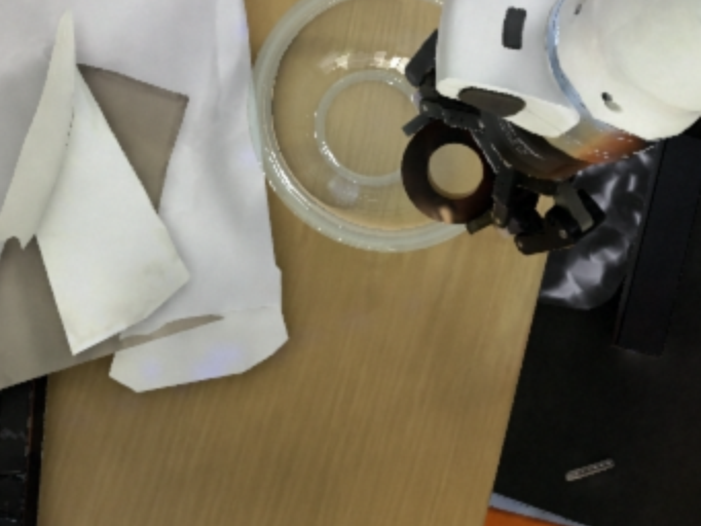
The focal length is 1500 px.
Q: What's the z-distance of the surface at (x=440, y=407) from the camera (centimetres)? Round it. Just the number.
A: 101
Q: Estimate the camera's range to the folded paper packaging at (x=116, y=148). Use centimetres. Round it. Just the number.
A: 94
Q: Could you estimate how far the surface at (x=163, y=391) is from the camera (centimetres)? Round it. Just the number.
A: 99
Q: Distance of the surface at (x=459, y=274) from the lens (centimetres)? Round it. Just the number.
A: 102
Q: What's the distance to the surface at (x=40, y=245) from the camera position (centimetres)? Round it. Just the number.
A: 91
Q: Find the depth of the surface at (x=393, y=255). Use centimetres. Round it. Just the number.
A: 101
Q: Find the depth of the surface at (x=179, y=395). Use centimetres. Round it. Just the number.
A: 99
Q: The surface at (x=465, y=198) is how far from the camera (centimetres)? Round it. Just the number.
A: 91
